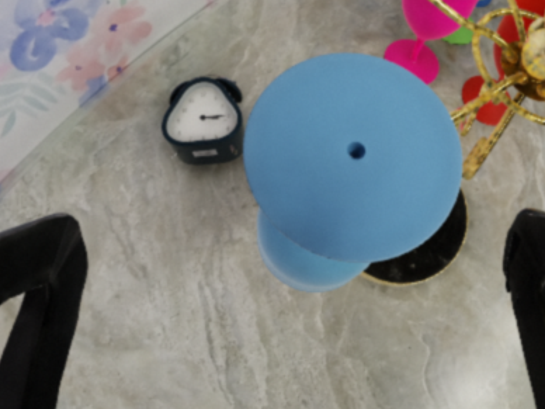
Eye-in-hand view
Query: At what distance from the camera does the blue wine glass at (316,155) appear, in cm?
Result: 13.5 cm
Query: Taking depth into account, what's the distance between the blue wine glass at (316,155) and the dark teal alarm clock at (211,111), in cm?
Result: 32.0 cm
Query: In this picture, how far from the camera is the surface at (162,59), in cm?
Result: 51.4 cm
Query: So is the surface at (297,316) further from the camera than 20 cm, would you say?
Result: yes
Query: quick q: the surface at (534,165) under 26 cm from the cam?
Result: no
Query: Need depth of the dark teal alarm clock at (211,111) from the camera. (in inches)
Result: 17.1 in
